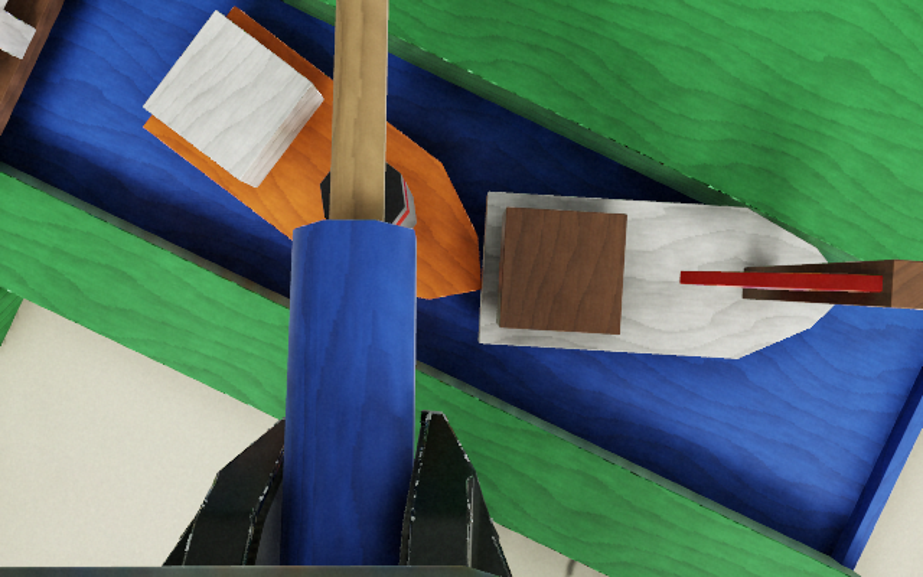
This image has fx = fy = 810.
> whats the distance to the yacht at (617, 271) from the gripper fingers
3.2 in, roughly.
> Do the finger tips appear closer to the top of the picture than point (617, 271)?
No.
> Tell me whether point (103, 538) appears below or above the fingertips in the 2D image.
Point (103, 538) appears below the fingertips in the 2D image.
